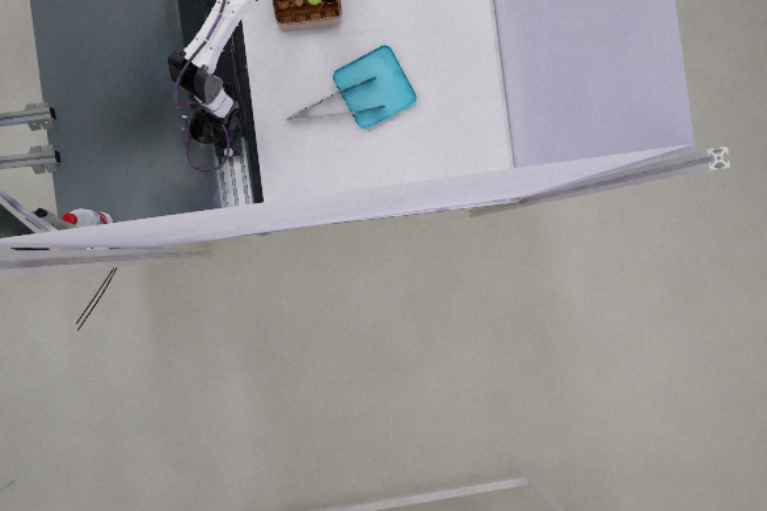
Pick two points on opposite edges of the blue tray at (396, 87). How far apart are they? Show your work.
Physical size ≈ 18.8 cm
Opposite edges: (358, 57), (390, 116)
Size in pixels = √((390 - 358)² + (116 - 57)²) = 67 px
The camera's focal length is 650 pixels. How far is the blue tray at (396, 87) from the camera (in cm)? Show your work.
Depth = focal length · physical size / size in pixels = 650 · 18.8 / 67 = 182.4 cm
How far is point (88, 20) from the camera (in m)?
1.801
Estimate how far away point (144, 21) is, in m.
1.807
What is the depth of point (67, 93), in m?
1.796
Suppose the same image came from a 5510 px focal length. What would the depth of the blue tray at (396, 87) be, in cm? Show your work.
Depth = focal length · physical size / size in pixels = 5510 · 18.8 / 67 = 1546.1 cm
